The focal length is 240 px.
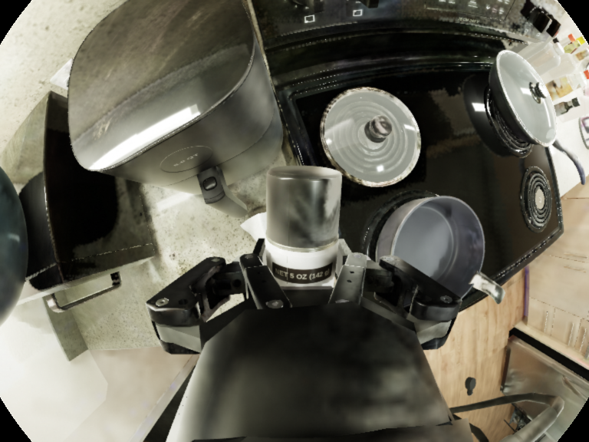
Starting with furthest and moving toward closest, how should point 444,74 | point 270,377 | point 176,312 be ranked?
point 444,74
point 176,312
point 270,377

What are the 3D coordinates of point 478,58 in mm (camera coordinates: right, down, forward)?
(473, -418, 374)

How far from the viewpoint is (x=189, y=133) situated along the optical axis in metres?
0.200

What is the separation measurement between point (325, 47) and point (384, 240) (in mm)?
346

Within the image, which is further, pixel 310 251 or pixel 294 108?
pixel 294 108

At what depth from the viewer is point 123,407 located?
522mm

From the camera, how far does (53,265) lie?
8.01 inches

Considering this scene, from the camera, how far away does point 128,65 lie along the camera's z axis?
0.175 meters

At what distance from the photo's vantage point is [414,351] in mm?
44

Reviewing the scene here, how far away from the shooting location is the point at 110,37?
17.0 cm

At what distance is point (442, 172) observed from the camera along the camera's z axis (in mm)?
408

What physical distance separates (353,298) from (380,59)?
0.487 metres

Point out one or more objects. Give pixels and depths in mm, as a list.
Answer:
- frying pan (515, 128): 347 mm
- black air fryer (205, 104): 181 mm

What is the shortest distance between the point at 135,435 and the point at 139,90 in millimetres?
1078

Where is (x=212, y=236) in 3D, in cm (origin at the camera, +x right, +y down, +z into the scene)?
(-17.3, 3.3, 47.6)

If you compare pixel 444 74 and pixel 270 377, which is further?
pixel 444 74

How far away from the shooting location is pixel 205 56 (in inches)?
6.94

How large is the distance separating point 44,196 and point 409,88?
68.0 cm
